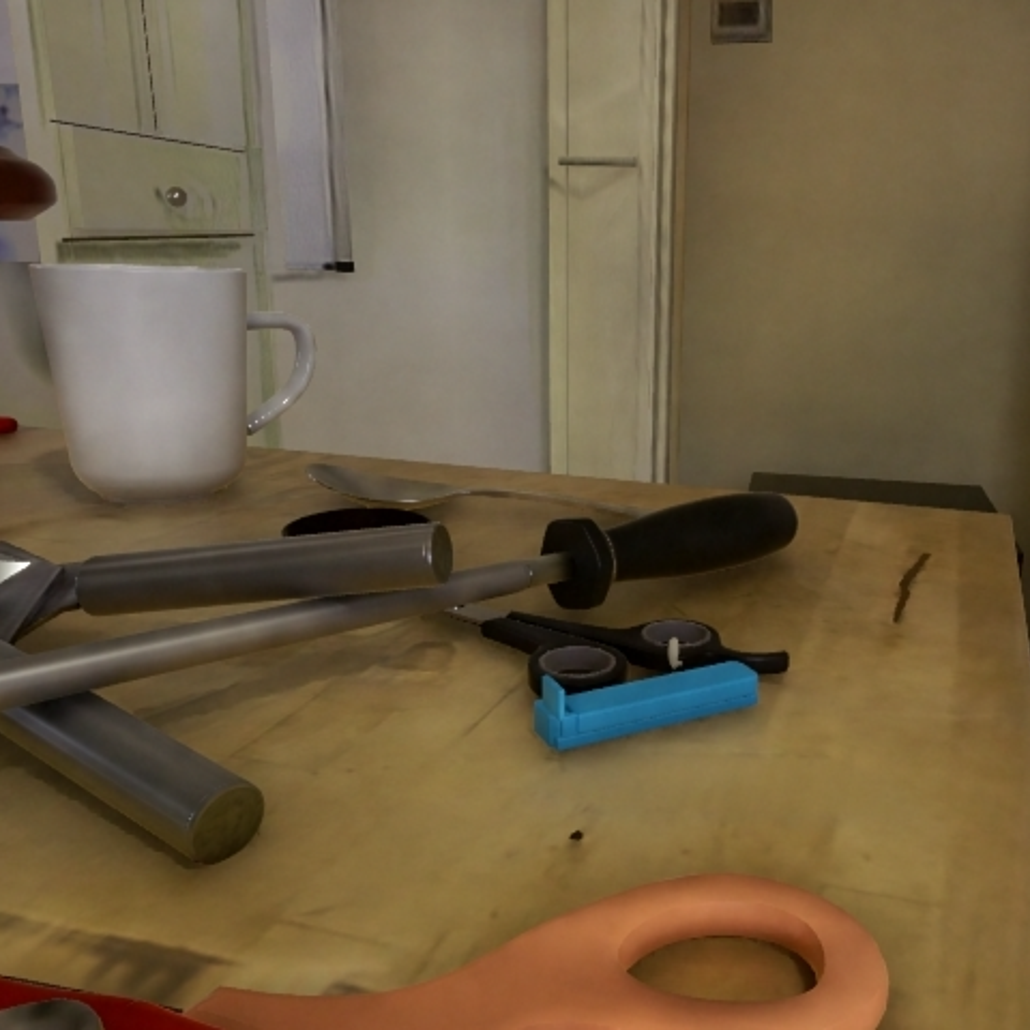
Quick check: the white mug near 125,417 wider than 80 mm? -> yes
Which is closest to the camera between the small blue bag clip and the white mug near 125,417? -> the small blue bag clip
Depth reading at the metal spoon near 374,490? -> 471 mm
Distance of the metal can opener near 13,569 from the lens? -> 292 mm
